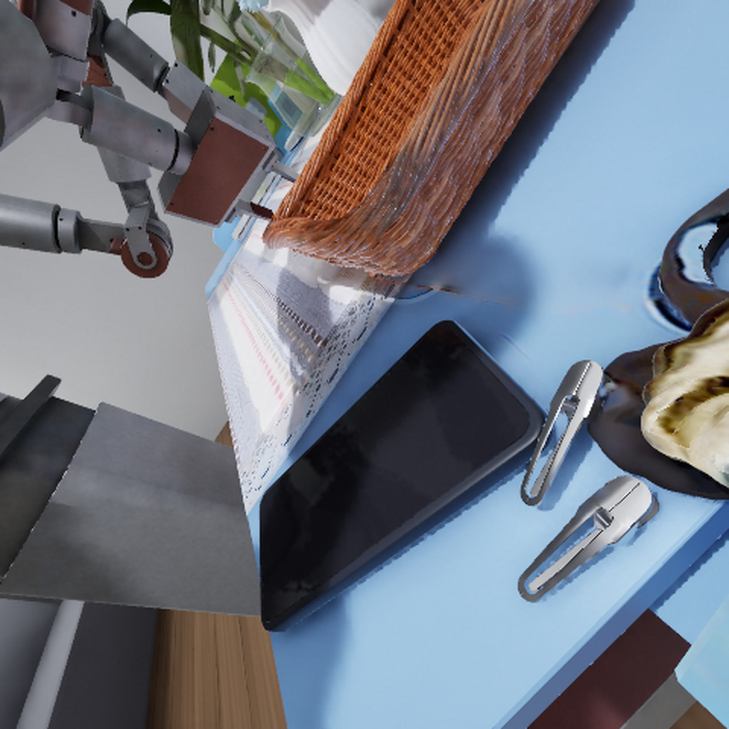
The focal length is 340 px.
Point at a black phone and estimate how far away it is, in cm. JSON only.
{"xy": [398, 435], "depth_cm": 15.1}
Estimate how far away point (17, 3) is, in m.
0.25
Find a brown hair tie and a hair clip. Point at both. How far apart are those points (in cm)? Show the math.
Brown hair tie: at (690, 296), depth ≈ 9.1 cm
Hair clip: at (614, 504), depth ≈ 8.7 cm
Offset across the image ≈ 5.9 cm
Depth offset = 9.1 − 8.7 = 0.4 cm
Distance = √(offset across the image² + depth offset²) = √(5.9² + 0.4²) = 5.9 cm
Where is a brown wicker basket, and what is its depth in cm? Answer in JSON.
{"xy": [337, 210], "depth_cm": 31.2}
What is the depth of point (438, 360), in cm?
15.2
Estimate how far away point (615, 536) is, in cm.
8.5
